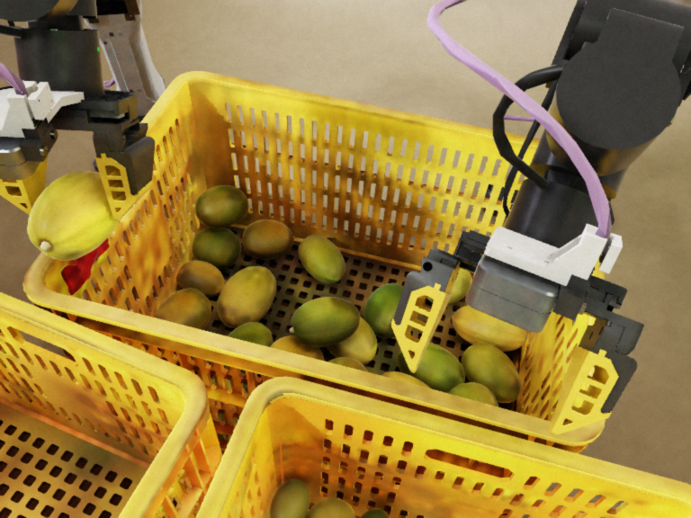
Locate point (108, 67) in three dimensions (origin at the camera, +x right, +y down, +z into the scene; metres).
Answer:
(-0.448, -0.361, 1.156)

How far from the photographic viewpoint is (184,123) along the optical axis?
73.7 centimetres

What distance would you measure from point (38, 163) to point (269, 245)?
447 millimetres

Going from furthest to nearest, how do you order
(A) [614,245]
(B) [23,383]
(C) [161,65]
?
1. (C) [161,65]
2. (B) [23,383]
3. (A) [614,245]

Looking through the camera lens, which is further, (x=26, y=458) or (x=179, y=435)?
(x=26, y=458)

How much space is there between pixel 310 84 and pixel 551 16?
59.6cm

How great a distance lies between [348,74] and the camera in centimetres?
117.9

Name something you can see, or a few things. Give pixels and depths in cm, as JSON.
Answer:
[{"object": "dark green mango", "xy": [307, 325], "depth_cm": 69.4}]

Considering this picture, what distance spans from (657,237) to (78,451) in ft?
2.806

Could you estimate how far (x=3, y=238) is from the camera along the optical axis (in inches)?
34.68

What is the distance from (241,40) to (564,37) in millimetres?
969

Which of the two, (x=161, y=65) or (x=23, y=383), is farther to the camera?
(x=161, y=65)

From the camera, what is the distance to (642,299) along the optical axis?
864mm

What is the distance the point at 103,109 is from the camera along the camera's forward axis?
0.431m

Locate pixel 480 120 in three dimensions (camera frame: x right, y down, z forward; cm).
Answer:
(24.3, -25.2, 110.7)

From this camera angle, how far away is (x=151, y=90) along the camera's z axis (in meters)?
0.805

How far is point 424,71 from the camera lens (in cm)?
119.7

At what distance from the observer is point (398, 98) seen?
1.137m
